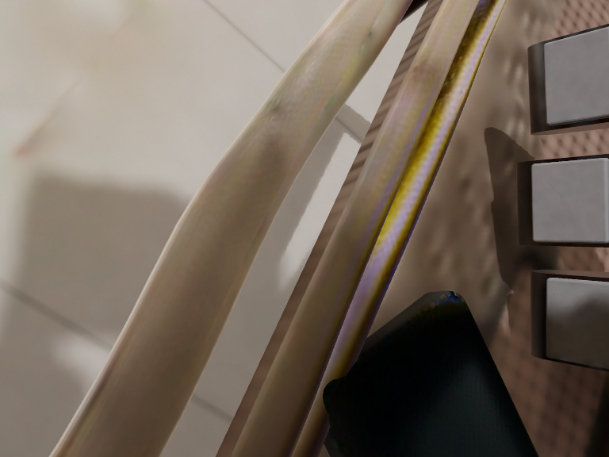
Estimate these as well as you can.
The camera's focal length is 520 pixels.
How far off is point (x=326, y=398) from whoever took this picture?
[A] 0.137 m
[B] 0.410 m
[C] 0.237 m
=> [A]
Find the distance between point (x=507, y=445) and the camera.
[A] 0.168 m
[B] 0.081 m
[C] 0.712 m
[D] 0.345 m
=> [A]
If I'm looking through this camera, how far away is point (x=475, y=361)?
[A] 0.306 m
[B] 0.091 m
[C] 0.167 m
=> [C]
